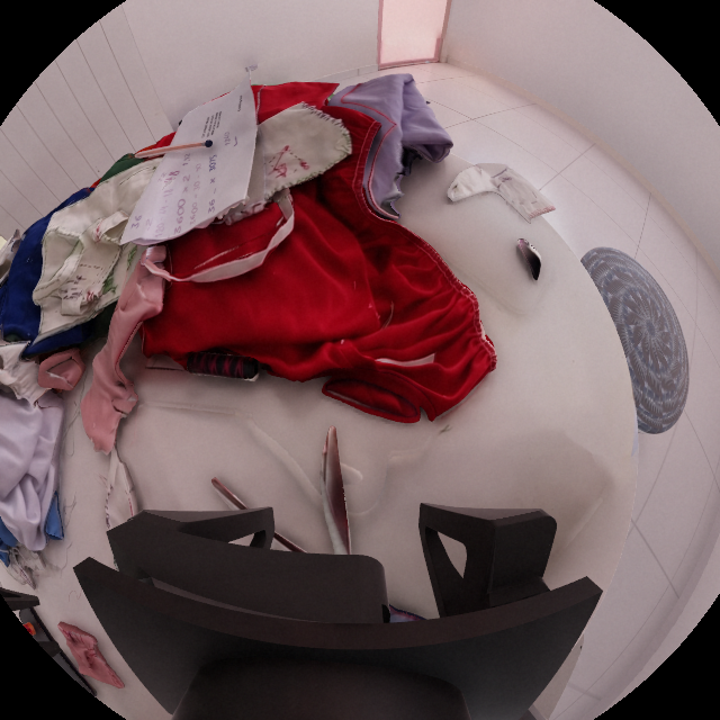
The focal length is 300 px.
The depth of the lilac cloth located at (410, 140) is 21 centimeters.
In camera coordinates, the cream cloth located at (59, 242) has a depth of 16 centimeters.
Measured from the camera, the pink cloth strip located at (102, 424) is 18 centimeters away.
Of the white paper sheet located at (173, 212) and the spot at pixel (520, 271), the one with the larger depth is the spot at pixel (520, 271).
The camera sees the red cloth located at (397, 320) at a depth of 20 centimeters.
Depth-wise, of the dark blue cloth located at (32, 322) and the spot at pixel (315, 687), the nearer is the spot at pixel (315, 687).
